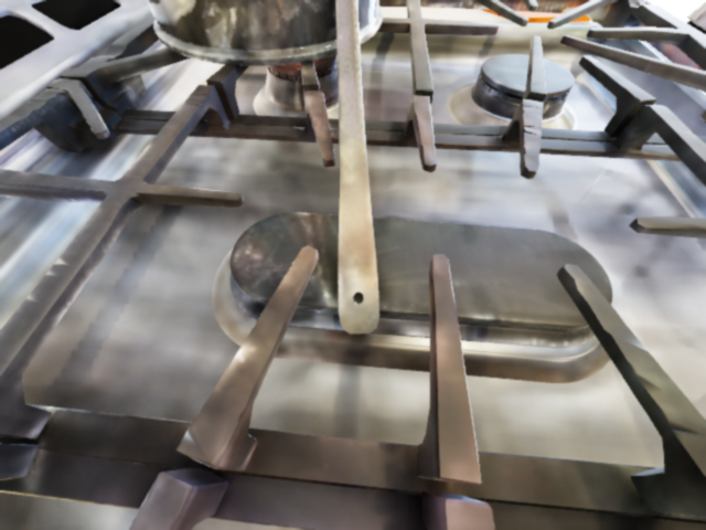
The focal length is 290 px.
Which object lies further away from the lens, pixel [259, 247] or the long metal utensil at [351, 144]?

pixel [259, 247]

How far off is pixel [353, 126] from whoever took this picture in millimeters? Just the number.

147

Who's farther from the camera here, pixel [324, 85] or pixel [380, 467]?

pixel [324, 85]

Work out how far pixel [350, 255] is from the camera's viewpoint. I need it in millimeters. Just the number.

153

